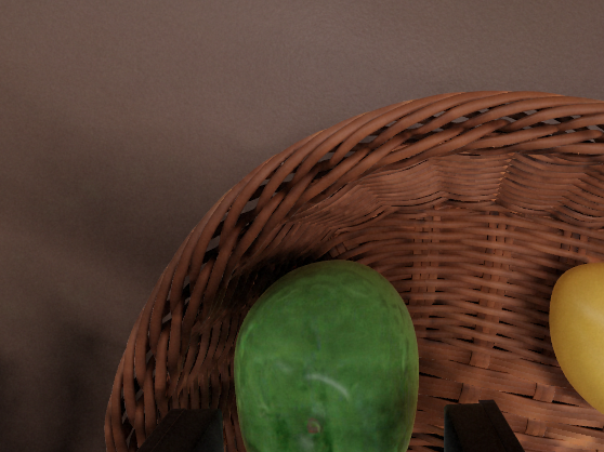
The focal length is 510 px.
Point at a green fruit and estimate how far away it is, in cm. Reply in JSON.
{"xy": [329, 440], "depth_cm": 14.2}
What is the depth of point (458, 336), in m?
0.215
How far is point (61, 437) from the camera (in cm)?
23.4
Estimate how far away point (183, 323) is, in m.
0.154
